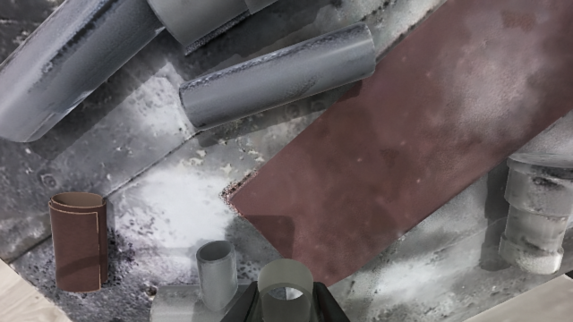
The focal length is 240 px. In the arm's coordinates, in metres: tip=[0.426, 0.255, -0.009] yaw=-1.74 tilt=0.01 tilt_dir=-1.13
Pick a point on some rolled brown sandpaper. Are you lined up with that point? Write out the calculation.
Rolled brown sandpaper: pixel (78, 261)
Going straight down, the gripper lands at: (286, 209)
Gap right in the image ≈ -0.131 m
Gap up in the image ≈ -0.027 m
Image right, in the arm's axes = (cos(yaw), sin(yaw)) = (cos(-1.74), sin(-1.74)) = (-0.168, -0.986)
Image up, in the arm's axes = (-sin(yaw), cos(yaw)) = (0.986, -0.168)
Move = gap right × image right + gap up × image up = -0.131 × (-0.168, -0.986) + (-0.027) × (0.986, -0.168) = (-0.005, 0.134) m
New position = tip + move = (0.426, 0.255) + (-0.005, 0.134) = (0.421, 0.389) m
Distance to move = √((-0.005)² + 0.134²) = 0.134 m
Lined up (within 0.02 m)? 0.134 ≥ 0.02, so no
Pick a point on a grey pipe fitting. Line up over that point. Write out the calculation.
Grey pipe fitting: pixel (547, 181)
Going straight down, the gripper lands at: (286, 209)
Gap right in the image ≈ 0.139 m
Gap up in the image ≈ 0.028 m
Image right, in the arm's axes = (cos(yaw), sin(yaw)) = (cos(-1.74), sin(-1.74)) = (-0.168, -0.986)
Image up, in the arm's axes = (-sin(yaw), cos(yaw)) = (0.986, -0.168)
Move = gap right × image right + gap up × image up = 0.139 × (-0.168, -0.986) + 0.028 × (0.986, -0.168) = (0.004, -0.142) m
New position = tip + move = (0.426, 0.255) + (0.004, -0.142) = (0.430, 0.113) m
Distance to move = √(0.004² + (-0.142)²) = 0.142 m
Lined up already (within 0.02 m)? 0.142 ≥ 0.02, so no
